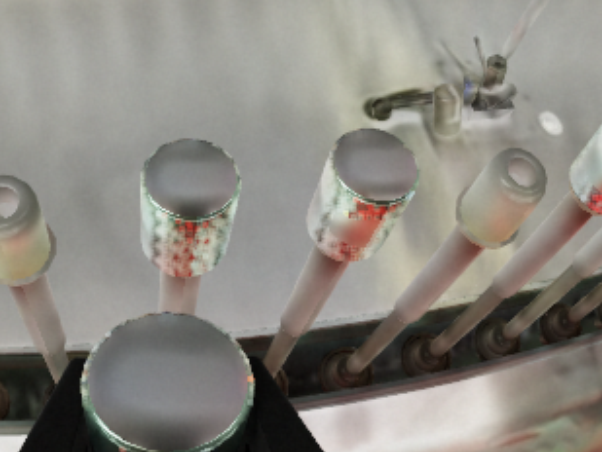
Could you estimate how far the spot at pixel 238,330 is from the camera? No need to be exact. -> 37 cm
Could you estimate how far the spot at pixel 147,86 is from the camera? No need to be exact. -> 44 cm
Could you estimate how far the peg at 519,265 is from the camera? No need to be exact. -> 28 cm
